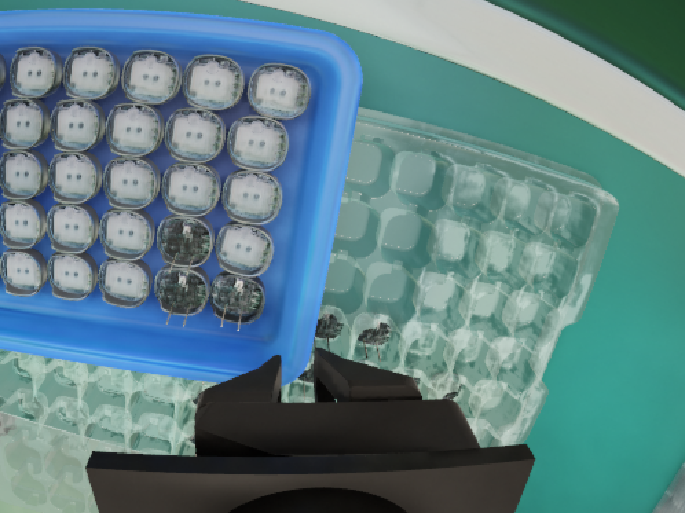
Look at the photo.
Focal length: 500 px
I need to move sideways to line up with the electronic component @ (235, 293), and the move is 2.9 centimeters to the left.
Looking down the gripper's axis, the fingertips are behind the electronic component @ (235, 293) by 5.3 centimeters.
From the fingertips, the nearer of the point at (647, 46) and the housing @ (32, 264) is the housing @ (32, 264).
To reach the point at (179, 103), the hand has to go left.
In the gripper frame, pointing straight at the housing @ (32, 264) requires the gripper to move up.
